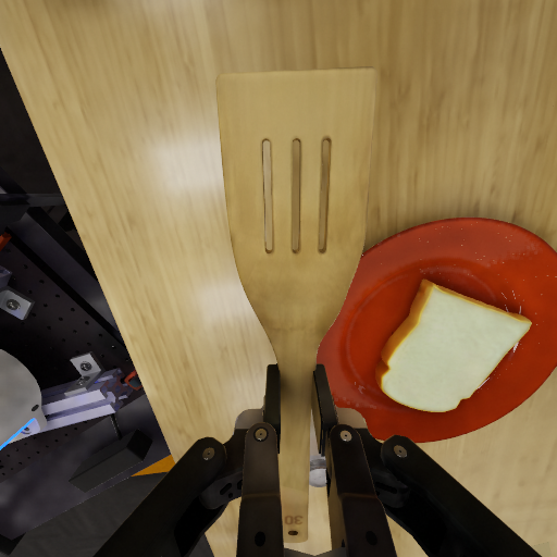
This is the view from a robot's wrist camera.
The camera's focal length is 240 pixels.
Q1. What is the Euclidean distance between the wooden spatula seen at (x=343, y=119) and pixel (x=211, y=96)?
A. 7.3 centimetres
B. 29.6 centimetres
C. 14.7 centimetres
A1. C. 14.7 centimetres

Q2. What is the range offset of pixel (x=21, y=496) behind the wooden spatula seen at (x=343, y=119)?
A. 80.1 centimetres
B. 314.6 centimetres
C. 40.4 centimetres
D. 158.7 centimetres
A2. C. 40.4 centimetres

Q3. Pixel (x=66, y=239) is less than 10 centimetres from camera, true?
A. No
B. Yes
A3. A. No

